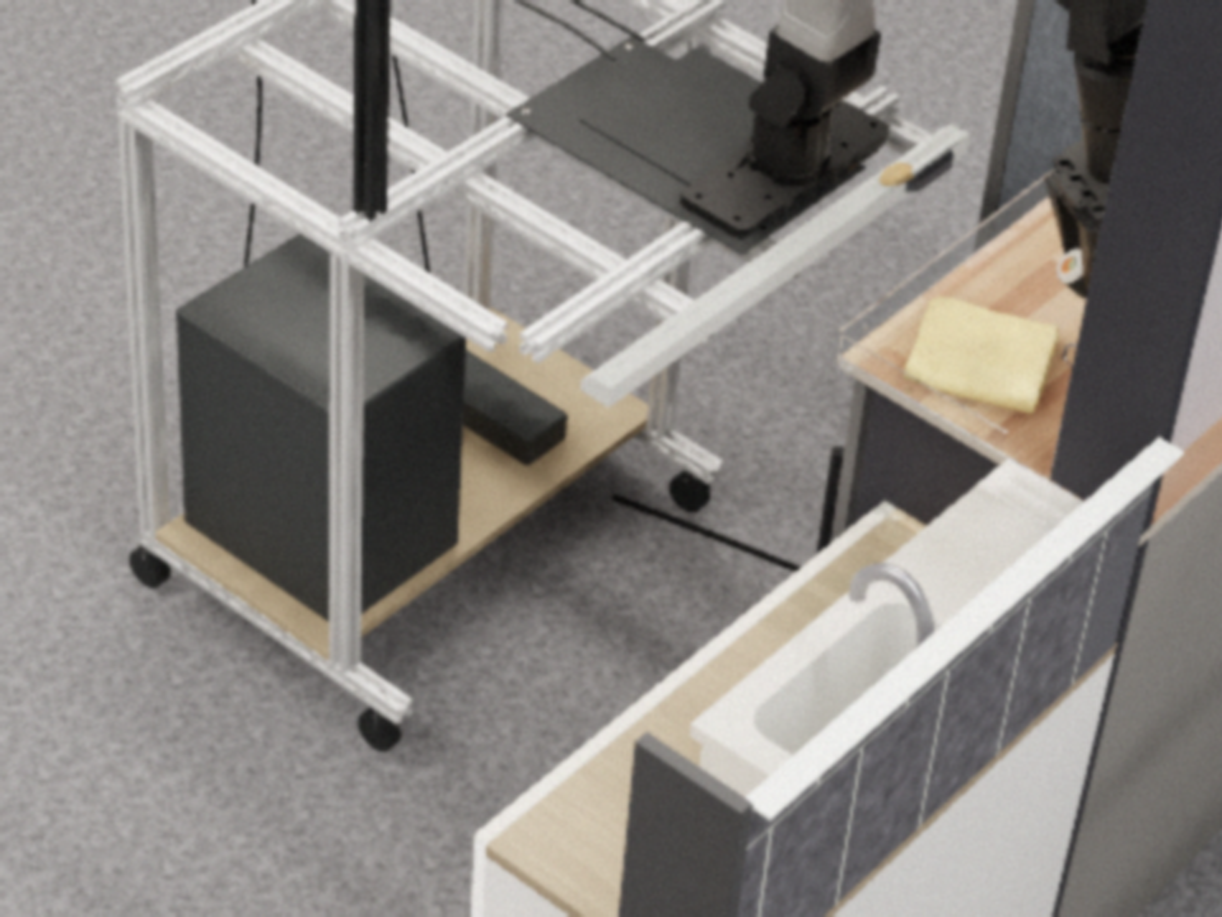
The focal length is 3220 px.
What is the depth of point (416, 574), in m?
2.982
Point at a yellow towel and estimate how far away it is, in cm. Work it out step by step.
Position in the image: (966, 337)
Edges: (919, 338), (1048, 372)
Apparent size = √((1048 - 919)² + (372 - 338)²) = 133 px
Physical size ≈ 10.4 cm
Distance from the camera = focal length · physical size / apparent size = 3220 · 10.4 / 133 = 251.8 cm
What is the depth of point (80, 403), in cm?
323.8
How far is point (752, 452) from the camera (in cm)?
328.8
